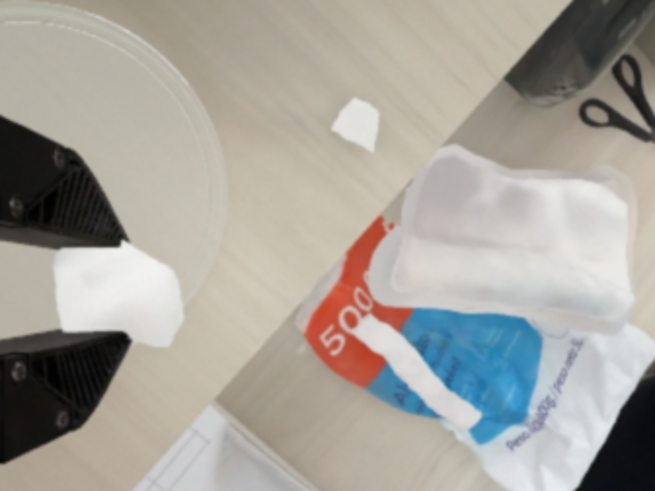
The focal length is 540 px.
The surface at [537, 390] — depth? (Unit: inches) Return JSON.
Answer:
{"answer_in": 21.5}
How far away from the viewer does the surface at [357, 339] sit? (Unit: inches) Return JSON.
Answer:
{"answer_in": 20.2}
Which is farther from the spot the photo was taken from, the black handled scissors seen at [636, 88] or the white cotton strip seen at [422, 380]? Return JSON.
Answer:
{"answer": "black handled scissors"}
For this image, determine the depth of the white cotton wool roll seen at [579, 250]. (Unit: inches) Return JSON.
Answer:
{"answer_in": 21.5}
